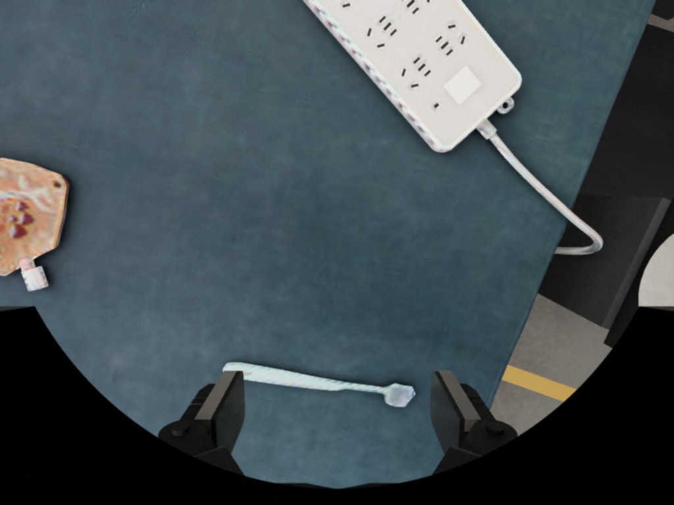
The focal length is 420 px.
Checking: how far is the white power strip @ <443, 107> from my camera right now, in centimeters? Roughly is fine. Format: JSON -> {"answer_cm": 37}
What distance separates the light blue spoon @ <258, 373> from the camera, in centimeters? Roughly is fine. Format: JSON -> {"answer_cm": 43}
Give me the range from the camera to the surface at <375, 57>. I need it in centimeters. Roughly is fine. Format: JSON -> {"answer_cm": 36}
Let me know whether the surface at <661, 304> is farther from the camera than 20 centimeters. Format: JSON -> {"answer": true}
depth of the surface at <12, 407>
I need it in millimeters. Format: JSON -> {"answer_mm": 15}
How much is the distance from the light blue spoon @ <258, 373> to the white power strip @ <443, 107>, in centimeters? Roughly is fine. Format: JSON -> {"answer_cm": 31}
